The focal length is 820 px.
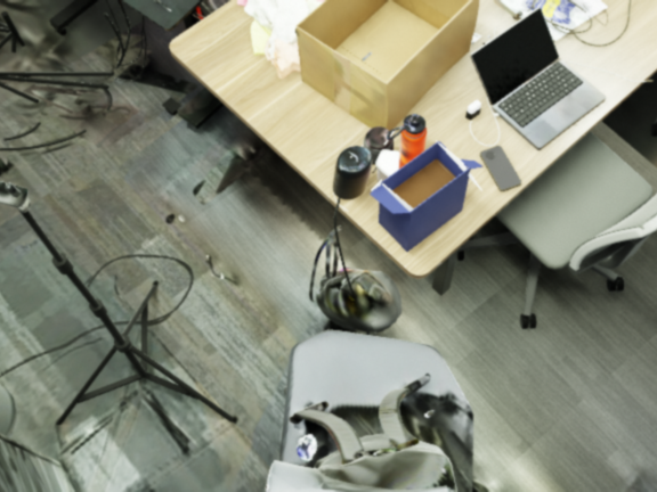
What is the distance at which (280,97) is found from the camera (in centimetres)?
267.8

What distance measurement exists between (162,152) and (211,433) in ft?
3.983

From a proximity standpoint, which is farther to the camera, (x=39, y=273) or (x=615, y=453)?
(x=39, y=273)

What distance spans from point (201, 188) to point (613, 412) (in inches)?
70.62

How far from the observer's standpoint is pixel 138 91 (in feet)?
11.723

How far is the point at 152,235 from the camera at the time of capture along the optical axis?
3246 mm

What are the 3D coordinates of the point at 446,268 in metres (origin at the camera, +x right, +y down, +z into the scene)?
(0.414, 0.078, 2.856)

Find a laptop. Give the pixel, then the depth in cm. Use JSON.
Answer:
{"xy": [559, 98], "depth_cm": 260.9}

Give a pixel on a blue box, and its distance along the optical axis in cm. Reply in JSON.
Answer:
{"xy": [431, 198], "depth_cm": 221.6}

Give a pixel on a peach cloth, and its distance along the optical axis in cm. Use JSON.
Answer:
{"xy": [283, 65], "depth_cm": 267.3}

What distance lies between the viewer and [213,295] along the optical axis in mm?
3116

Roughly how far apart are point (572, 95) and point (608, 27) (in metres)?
0.341

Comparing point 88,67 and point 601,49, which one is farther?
point 88,67

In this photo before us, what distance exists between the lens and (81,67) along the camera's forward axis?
364.6cm

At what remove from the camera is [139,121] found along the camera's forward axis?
3501mm

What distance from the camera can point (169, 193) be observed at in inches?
131.17

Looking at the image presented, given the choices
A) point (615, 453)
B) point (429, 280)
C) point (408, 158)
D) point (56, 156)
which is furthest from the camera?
point (56, 156)

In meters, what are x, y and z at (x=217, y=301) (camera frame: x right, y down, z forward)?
(-0.419, 0.209, 3.104)

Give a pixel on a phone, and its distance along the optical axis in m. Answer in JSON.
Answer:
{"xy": [500, 158], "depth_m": 2.524}

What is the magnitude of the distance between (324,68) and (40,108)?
158.3 cm

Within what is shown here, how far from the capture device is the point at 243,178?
3350mm

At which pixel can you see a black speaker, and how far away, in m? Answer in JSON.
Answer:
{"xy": [356, 161], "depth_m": 2.356}
